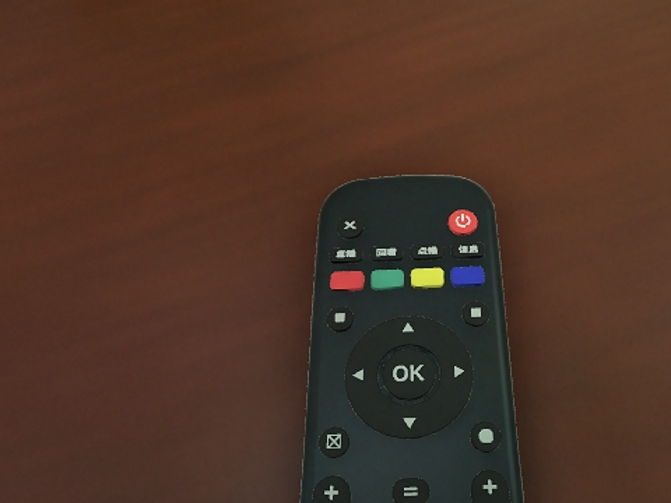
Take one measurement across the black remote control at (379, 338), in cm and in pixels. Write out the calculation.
Actual span ≈ 4.2 cm
Opposite edges: (310, 338), (508, 338)
Span in pixels = 508 - 310 = 198 px
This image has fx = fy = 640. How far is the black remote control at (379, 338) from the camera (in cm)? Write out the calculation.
Distance from the camera = focal length * actual span / span in pixels = 640 * 4.2 / 198 = 13.6 cm
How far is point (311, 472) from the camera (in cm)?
11.9
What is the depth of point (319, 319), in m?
0.14
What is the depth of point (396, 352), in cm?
13.0
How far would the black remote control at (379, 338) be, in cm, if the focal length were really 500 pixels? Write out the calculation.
Distance from the camera = focal length * actual span / span in pixels = 500 * 4.2 / 198 = 10.6 cm
